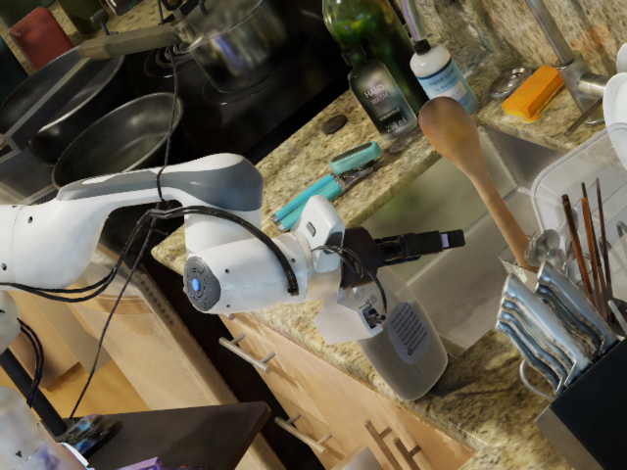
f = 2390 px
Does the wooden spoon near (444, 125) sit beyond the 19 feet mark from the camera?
no
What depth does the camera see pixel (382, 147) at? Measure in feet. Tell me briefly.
Close to 12.7 feet.
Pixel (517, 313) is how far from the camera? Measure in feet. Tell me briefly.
Roughly 8.9 feet from the viewpoint.
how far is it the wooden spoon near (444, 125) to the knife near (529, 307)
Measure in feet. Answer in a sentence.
That's roughly 1.4 feet.
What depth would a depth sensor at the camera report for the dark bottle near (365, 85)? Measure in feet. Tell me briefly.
Somewhere near 12.6 feet.
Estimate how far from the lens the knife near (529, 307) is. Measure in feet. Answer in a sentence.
The knife near (529, 307) sits about 8.9 feet away.
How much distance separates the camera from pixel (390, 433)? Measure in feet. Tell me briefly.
Somewhere near 11.9 feet.
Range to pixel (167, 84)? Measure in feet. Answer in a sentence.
The depth is 14.9 feet.
